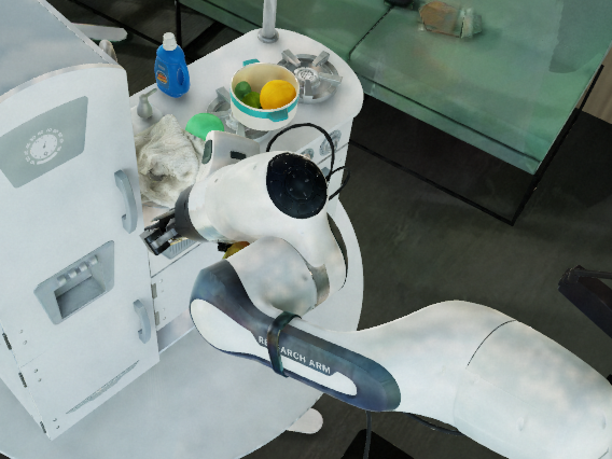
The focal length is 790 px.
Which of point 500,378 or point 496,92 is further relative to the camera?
point 496,92

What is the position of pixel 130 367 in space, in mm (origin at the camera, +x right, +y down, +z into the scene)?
(-335, 265, 1515)

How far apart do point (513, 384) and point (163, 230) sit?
0.535 meters

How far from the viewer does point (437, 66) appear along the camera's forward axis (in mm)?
2799

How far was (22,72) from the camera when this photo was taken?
38.21 inches

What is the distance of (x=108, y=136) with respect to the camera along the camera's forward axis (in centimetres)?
103.4

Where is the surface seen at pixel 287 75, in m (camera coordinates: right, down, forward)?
(-0.035, -0.281, 1.456)

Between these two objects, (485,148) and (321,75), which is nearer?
(321,75)

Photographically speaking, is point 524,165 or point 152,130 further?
point 524,165

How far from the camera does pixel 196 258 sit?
143.6 cm

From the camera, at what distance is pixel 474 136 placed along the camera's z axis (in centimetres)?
274.4

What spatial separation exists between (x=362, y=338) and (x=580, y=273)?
494 millimetres

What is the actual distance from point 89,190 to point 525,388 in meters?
0.671

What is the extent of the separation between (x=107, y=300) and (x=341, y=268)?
57.5cm

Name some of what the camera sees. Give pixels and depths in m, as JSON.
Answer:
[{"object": "blue bottle", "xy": [176, 77], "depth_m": 1.454}, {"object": "cream pot", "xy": [266, 72], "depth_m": 1.469}]

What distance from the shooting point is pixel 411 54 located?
2.824m

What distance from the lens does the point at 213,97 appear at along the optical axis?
4.952 ft

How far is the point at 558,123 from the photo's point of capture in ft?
8.786
